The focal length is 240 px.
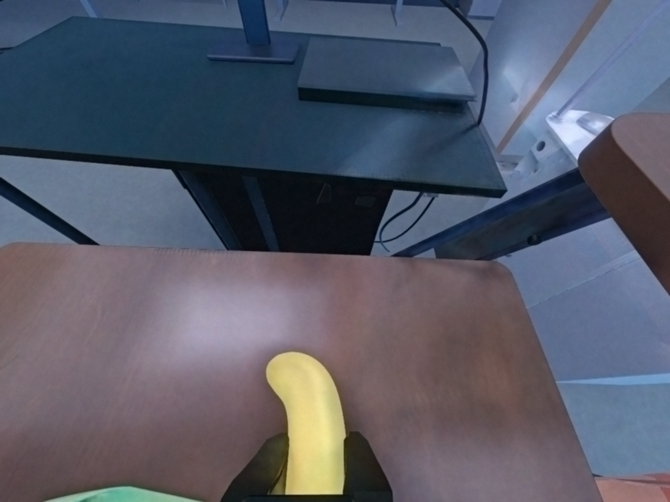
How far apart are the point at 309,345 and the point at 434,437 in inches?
3.71

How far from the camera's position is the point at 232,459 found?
0.447 ft

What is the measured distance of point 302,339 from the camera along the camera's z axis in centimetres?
17.2

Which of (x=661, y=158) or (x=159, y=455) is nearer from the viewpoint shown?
(x=661, y=158)

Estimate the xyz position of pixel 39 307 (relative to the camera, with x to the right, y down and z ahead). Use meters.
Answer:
(-0.219, 0.042, 0.178)

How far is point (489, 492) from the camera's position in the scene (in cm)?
13.2

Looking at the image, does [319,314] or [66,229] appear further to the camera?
[66,229]

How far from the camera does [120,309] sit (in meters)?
0.179

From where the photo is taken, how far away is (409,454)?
5.51 inches

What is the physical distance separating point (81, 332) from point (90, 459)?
0.081 metres

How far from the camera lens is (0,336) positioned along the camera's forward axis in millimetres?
167

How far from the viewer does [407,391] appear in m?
0.157

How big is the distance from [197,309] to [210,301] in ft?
0.033

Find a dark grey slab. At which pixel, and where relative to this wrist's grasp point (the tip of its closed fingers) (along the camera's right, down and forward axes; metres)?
(423,85), offset (0.190, -0.438, 0.376)

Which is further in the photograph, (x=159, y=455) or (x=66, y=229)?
(x=66, y=229)

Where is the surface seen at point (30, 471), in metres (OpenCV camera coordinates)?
(-0.167, 0.121, 0.131)

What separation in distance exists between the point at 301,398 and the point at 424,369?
91mm

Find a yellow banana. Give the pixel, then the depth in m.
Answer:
[315, 459], 0.101 m

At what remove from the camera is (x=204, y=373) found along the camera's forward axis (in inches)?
6.24
